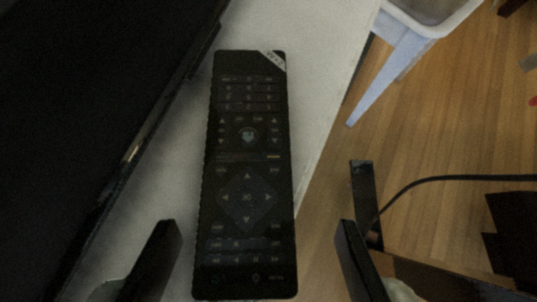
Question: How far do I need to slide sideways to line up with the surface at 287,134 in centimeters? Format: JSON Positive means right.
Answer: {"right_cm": 1.8}

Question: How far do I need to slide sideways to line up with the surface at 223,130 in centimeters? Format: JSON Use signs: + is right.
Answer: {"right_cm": -2.3}

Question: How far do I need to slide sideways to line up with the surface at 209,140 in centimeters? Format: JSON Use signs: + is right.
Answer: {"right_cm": -3.2}

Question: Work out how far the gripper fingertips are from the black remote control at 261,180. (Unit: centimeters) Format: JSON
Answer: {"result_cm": 1.8}

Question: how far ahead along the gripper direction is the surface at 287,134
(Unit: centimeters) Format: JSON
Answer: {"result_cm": 3.3}

